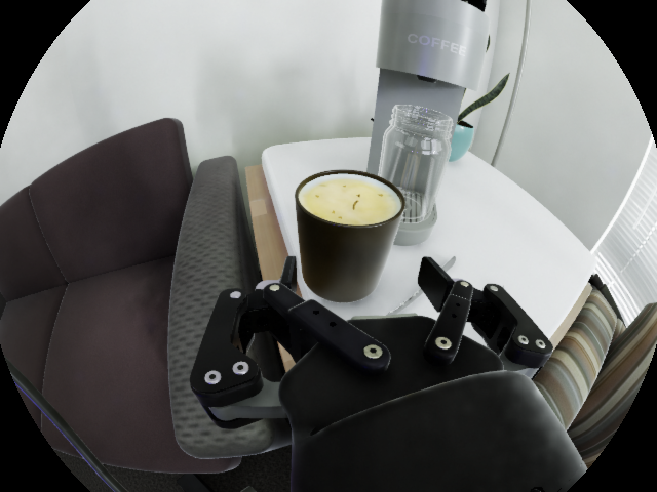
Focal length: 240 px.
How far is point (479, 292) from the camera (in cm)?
11.4
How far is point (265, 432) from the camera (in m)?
0.19
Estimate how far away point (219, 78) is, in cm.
50.4
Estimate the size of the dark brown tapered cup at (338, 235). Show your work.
True size ≈ 12.3 cm
Edges: (319, 296), (359, 171)
Size in pixels = √((359 − 319)² + (296 − 171)²) = 131 px
